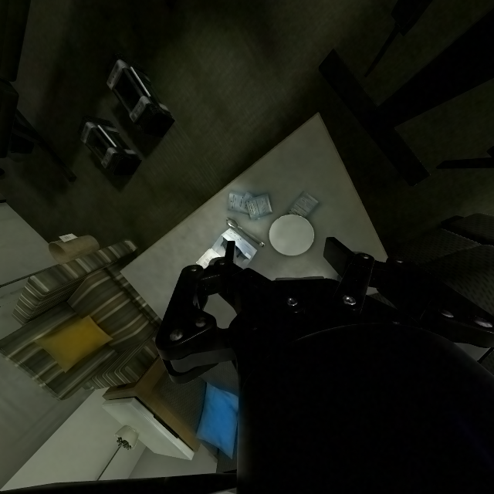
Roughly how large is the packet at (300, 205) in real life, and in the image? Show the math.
Physical size ≈ 6.1 cm
Edge pixels: (295, 200), (310, 213)
Apparent size = √((310 - 295)² + (213 - 200)²) = 20 px
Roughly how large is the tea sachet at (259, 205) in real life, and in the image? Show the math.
Physical size ≈ 7.3 cm
Edge pixels: (248, 209), (270, 203)
Apparent size = √((270 - 248)² + (209 - 203)²) = 23 px
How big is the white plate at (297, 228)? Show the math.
Physical size ≈ 14.0 cm
Edge pixels: (269, 235), (314, 235)
Apparent size = 314 - 269 = 45 px
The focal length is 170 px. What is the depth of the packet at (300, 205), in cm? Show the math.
Distance from the camera = focal length × physical size / apparent size = 170 × 6.1 / 20 = 51.9 cm
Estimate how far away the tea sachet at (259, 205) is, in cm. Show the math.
Distance from the camera = focal length × physical size / apparent size = 170 × 7.3 / 23 = 54.0 cm
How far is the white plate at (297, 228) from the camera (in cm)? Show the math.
Distance from the camera = focal length × physical size / apparent size = 170 × 14.0 / 45 = 52.9 cm
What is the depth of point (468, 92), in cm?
62.0
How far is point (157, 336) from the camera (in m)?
0.068
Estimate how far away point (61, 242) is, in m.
1.370
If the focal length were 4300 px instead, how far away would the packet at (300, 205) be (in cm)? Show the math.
Distance from the camera = focal length × physical size / apparent size = 4300 × 6.1 / 20 = 1311.5 cm
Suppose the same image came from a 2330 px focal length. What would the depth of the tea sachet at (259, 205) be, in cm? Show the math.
Distance from the camera = focal length × physical size / apparent size = 2330 × 7.3 / 23 = 739.5 cm
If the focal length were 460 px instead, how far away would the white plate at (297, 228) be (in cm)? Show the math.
Distance from the camera = focal length × physical size / apparent size = 460 × 14.0 / 45 = 143.1 cm
